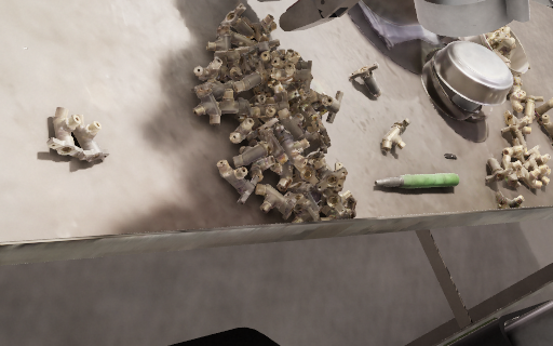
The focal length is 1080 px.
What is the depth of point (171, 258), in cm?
200.7
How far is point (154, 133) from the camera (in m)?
1.004
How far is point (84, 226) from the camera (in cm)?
88.8
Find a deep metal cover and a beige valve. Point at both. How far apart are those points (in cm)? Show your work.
Deep metal cover: at (461, 68), depth ≈ 135.6 cm
Beige valve: at (513, 93), depth ≈ 153.8 cm
Gap across the image ≈ 10.6 cm
Depth gap = 153.8 - 135.6 = 18.2 cm
Distance = sqrt(gap across the image^2 + depth gap^2) = sqrt(10.6^2 + 18.2^2) = 21.1 cm
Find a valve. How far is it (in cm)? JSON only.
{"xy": [221, 34], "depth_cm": 112.1}
